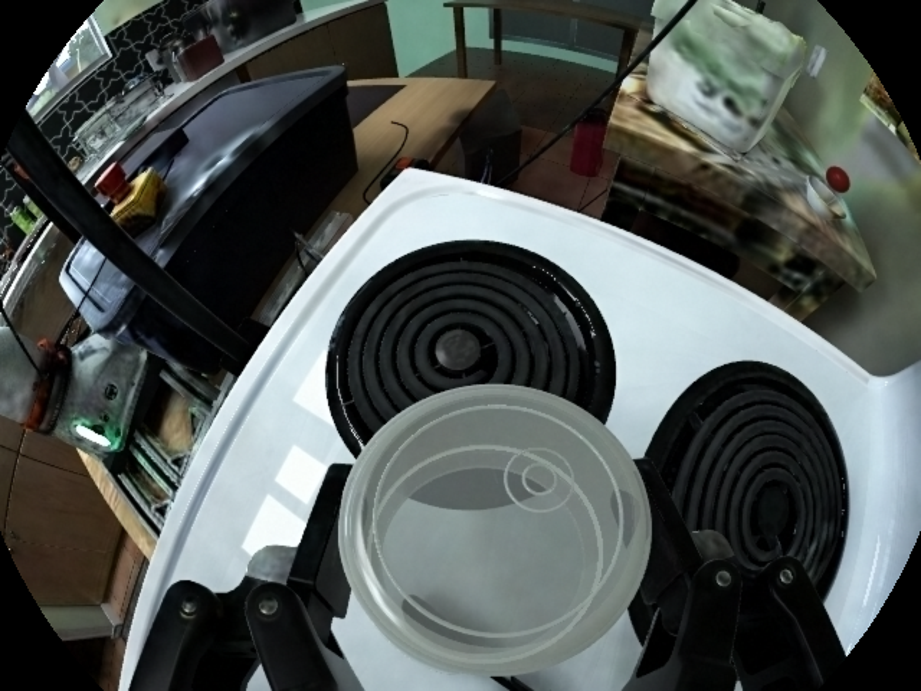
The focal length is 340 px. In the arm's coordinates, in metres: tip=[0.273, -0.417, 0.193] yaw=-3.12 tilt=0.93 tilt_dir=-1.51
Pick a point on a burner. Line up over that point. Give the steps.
Burner: pixel (464, 357)
Going straight down, the gripper lands at: (486, 481)
Error right in the image ≈ -0.011 m
Error up in the image ≈ 0.073 m
Image right, in the arm's axes = (cos(yaw), sin(yaw)) = (cos(-3.12), sin(-3.12)) = (-1.000, -0.022)
Image up, in the arm's axes = (-sin(yaw), cos(yaw)) = (0.022, -1.000)
Move = error right × image right + error up × image up = -0.011 × (-1.000, -0.022) + 0.073 × (0.022, -1.000) = (0.013, -0.073) m
Target = tip + move = (0.273, -0.417) + (0.013, -0.073) = (0.286, -0.490) m
Distance to move = √(0.013² + (-0.073)²) = 0.074 m
Lined up already (within 0.02 m)? 0.074 ≥ 0.02, so no
